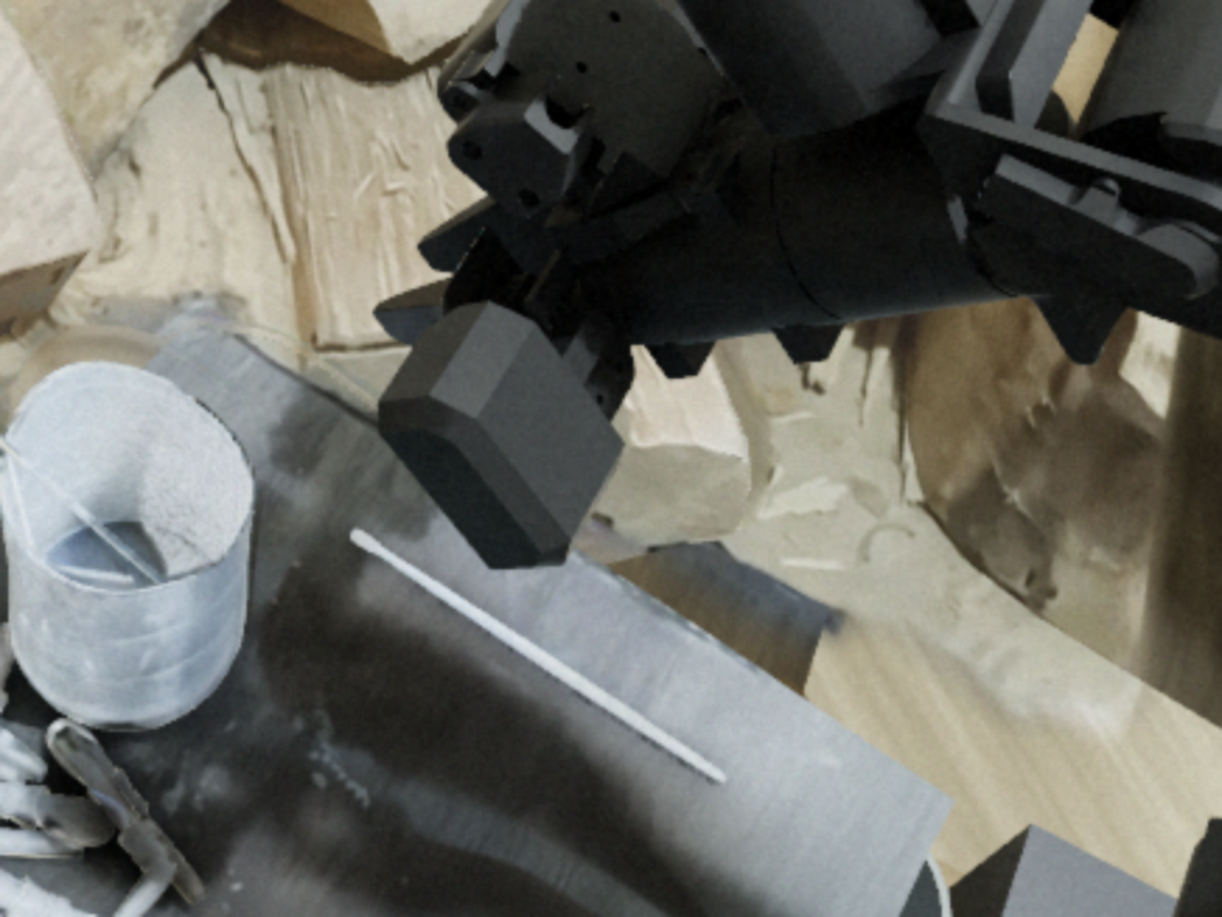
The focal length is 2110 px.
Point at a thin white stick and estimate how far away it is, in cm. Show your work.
Location: (542, 654)
Edges: (353, 532), (725, 780)
Size in the image = sqrt((725 - 353)^2 + (780 - 532)^2) = 447 px
Real size ≈ 16.8 cm
Distance = focal length * real size / size in the image = 2110 * 16.8 / 447 = 79.3 cm
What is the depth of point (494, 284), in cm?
56.1
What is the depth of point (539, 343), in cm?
52.4
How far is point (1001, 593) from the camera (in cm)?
114.0
